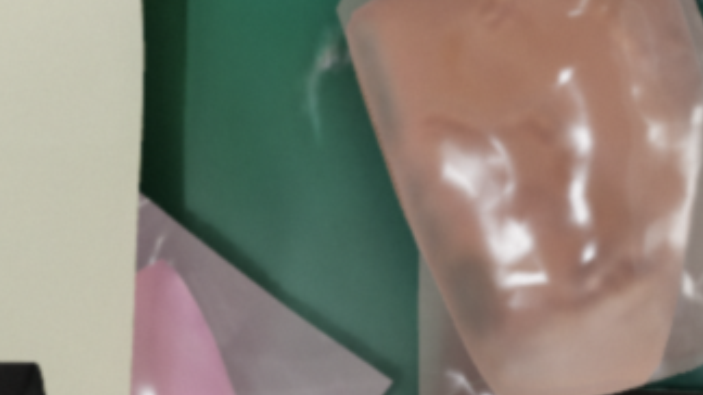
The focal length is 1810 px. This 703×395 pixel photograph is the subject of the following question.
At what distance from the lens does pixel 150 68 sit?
282 millimetres

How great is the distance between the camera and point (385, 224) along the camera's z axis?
279mm

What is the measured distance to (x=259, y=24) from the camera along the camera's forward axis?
0.925 feet

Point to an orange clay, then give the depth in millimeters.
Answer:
[625,255], 251 millimeters

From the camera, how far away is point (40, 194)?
261 millimetres

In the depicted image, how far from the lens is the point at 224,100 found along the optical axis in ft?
0.923
